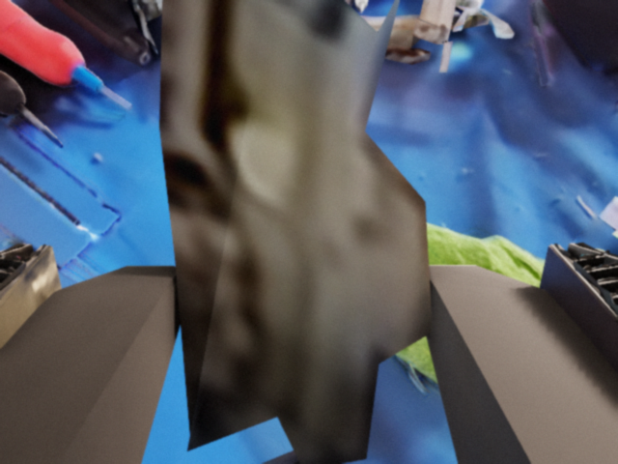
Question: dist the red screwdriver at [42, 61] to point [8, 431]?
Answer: ~0.285 m

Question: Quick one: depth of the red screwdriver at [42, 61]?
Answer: ~0.291 m

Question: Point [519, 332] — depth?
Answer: ~0.070 m

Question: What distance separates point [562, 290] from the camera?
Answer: ~0.076 m

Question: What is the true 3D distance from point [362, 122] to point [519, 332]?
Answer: ~0.037 m

